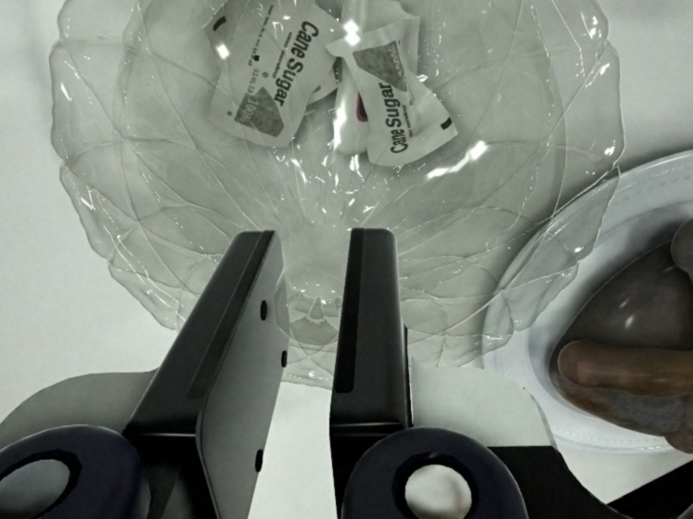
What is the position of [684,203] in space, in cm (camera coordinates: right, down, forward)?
(14.8, -2.5, 19.6)

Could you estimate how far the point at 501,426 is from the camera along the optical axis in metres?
0.04

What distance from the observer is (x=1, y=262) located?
0.24m

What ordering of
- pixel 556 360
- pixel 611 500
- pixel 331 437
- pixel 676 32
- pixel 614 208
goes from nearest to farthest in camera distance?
pixel 331 437
pixel 676 32
pixel 614 208
pixel 556 360
pixel 611 500

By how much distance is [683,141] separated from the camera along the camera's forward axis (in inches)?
7.34

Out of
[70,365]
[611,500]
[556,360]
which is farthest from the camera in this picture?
[611,500]

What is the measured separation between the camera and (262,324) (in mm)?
61

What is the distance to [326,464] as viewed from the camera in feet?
1.00

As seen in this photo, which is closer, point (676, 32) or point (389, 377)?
point (389, 377)

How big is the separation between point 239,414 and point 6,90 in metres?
0.20

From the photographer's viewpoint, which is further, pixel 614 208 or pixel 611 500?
pixel 611 500

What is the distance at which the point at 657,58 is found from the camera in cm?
17.1

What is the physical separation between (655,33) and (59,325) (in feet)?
0.99

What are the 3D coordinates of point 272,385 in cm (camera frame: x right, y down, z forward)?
(-1.0, 1.8, 6.7)

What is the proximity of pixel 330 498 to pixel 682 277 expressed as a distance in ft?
0.83

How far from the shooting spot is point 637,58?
17.2 centimetres

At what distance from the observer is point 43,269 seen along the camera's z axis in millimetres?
237

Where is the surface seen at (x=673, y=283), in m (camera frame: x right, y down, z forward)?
(0.141, 0.010, 0.193)

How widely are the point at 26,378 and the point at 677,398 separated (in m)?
0.34

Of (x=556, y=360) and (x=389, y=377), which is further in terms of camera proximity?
(x=556, y=360)

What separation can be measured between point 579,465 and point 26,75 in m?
0.36

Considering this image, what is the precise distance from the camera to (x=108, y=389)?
4.7 centimetres

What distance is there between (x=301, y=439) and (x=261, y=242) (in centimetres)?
25.5
